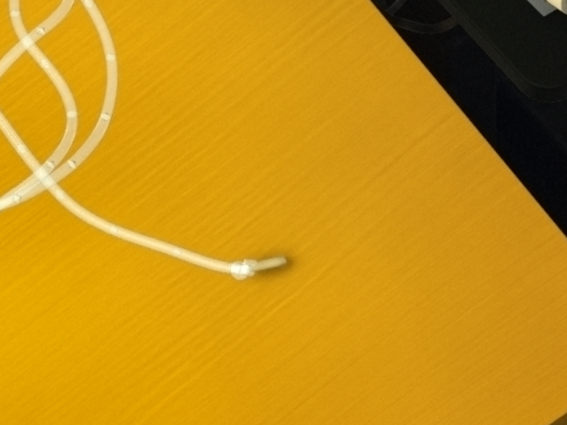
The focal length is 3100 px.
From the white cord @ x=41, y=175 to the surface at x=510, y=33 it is 0.29m.
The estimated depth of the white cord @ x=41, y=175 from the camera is 1.80m.
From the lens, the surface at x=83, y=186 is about 1.81m away.
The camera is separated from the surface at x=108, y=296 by 1.77m.
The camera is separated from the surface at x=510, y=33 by 1.83m.
